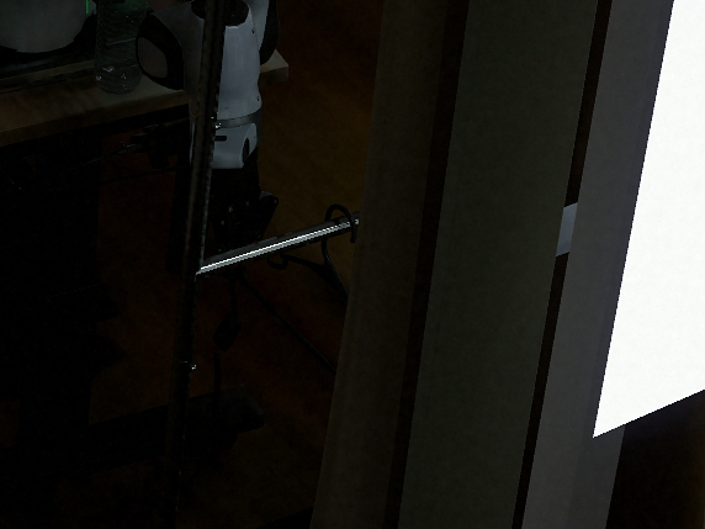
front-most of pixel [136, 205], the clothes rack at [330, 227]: the clothes rack at [330, 227]
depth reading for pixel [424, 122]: 2.61 meters
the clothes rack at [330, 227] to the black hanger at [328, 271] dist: 0.08 meters
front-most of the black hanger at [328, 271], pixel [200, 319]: the black hanger at [328, 271]
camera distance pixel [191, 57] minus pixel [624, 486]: 0.93 meters
